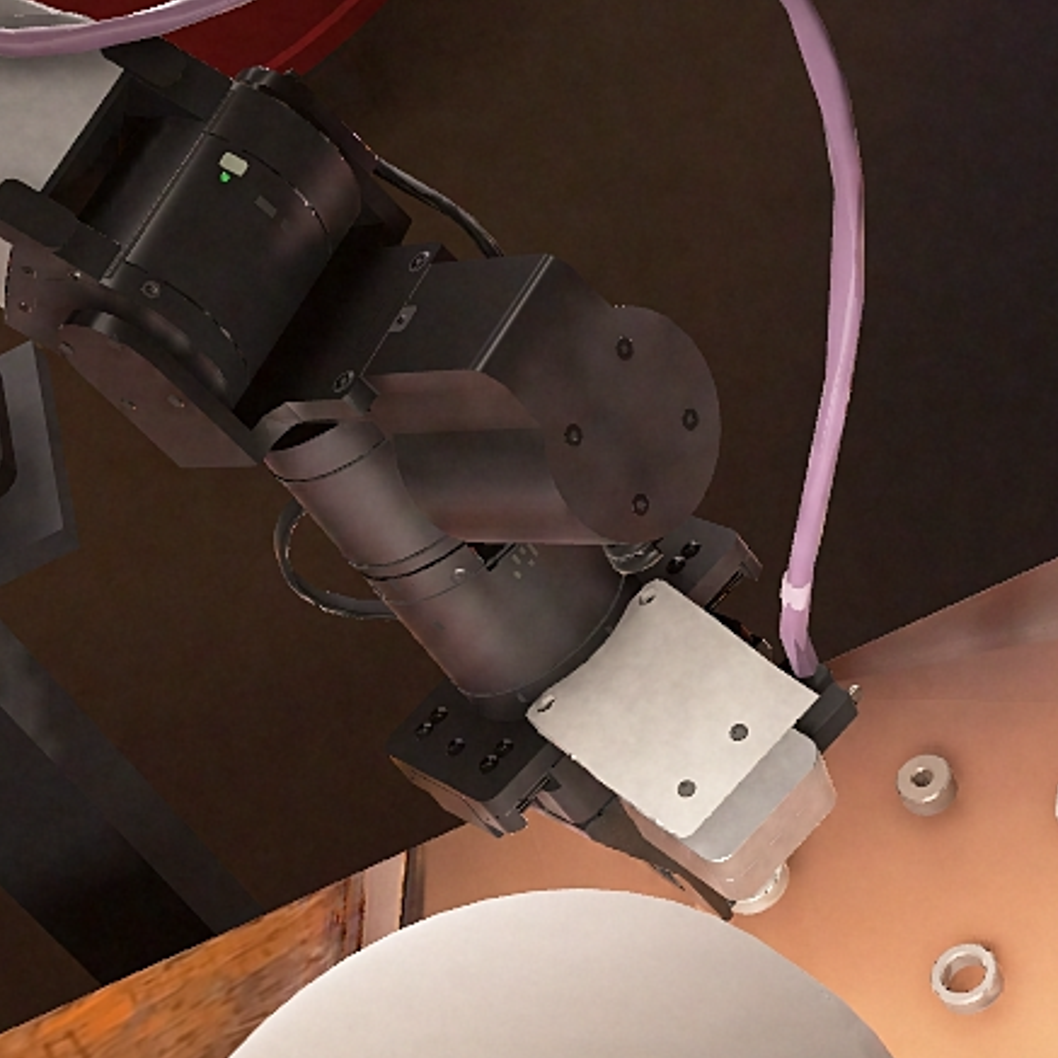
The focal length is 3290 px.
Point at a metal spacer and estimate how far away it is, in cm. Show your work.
Location: (979, 957)
Endpoints: (939, 997), (997, 958)
Span in the image = sqrt((997 - 939)^2 + (997 - 958)^2) = 70 px
Actual span: about 1.9 cm
Distance = focal length * actual span / span in the image = 3290 * 1.9 / 70 = 89.3 cm
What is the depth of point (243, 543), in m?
2.290
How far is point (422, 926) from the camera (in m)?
0.550
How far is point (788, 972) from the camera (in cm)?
51.6
